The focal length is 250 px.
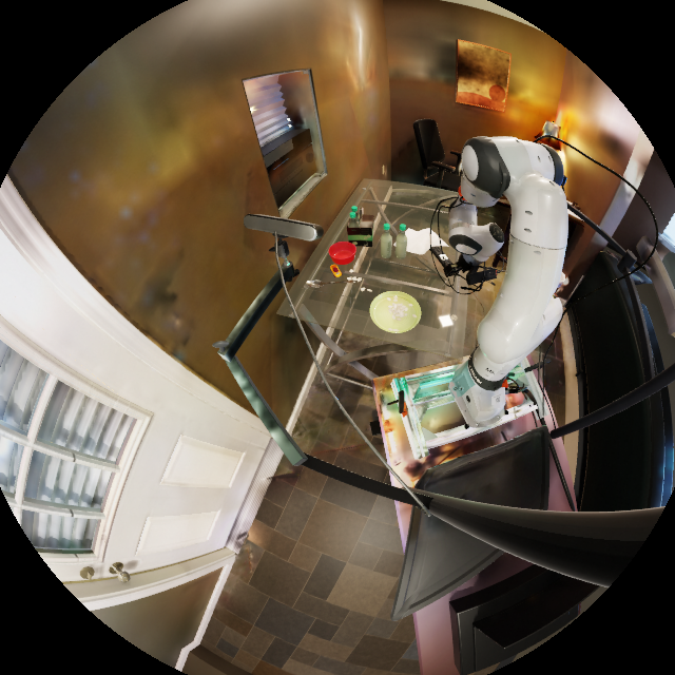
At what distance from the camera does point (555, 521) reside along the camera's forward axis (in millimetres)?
70

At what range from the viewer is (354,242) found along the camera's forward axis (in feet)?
3.63

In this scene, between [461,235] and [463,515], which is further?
[461,235]

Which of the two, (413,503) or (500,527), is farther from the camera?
(413,503)

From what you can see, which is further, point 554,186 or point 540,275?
point 540,275

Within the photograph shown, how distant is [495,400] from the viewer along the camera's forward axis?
606 mm

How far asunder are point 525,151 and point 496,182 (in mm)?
93

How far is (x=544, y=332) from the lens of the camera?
1.312ft

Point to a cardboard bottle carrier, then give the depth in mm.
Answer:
[358,237], 1082 mm

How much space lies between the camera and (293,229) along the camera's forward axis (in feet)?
1.41

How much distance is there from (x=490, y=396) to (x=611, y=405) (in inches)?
14.46

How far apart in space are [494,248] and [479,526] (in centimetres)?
75.9

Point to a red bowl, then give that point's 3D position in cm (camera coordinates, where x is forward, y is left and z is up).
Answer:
(338, 254), at (110.6, -0.2, 37.3)

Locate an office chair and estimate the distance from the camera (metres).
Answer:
(429,148), 1.876 metres

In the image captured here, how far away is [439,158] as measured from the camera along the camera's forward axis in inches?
79.57

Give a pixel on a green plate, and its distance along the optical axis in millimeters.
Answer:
(382, 307), 924 millimeters

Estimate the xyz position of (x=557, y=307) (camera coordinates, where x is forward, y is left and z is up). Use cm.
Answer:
(40.2, -47.4, 6.5)

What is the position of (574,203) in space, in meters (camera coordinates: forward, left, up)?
(1.227, -1.950, 1.108)

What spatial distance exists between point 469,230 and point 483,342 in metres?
0.41

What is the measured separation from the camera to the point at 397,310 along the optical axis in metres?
0.90

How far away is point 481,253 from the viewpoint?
0.70 metres
